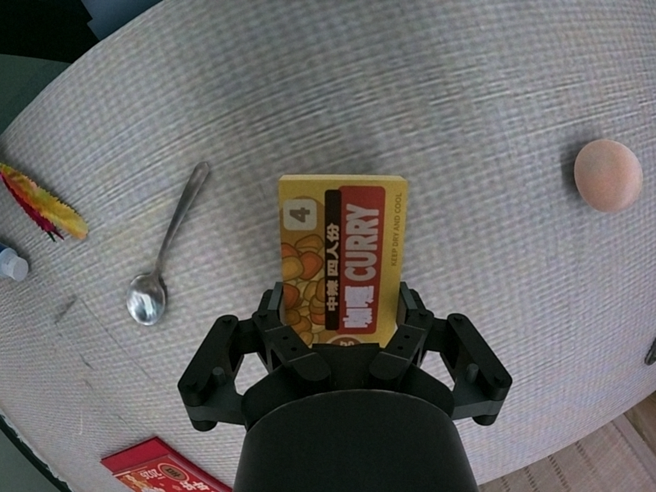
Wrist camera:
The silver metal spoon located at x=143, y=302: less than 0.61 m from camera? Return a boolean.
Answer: True
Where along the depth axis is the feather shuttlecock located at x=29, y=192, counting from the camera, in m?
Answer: 0.225 m.
